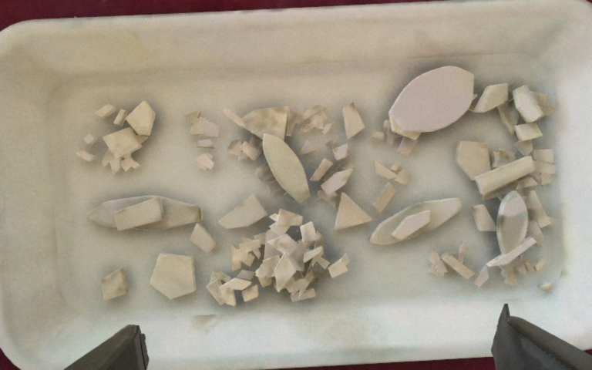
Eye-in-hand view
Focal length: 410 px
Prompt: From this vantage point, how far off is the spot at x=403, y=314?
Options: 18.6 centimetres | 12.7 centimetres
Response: 18.6 centimetres

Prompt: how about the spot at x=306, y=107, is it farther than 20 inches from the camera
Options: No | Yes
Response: No

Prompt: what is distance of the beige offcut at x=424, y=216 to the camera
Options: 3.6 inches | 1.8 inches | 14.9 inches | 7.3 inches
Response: 7.3 inches

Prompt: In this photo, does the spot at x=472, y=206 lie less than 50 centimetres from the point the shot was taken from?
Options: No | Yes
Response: Yes

